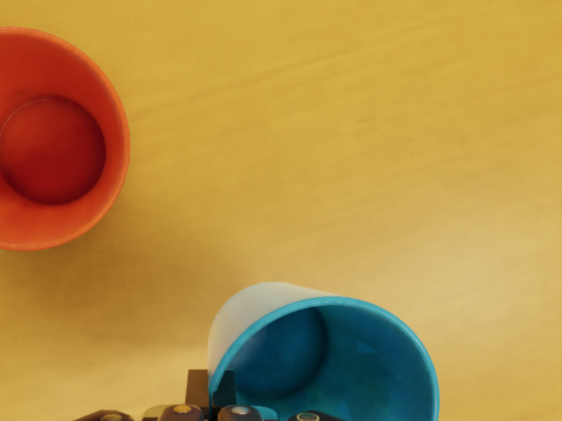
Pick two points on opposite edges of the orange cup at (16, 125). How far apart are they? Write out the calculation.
Actual size ≈ 7.8 cm
Opposite edges: (16, 26), (16, 250)
Size in the image = 250 − 26 = 224 px
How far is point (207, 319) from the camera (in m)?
0.32
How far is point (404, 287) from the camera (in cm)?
32.6
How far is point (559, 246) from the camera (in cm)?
33.4
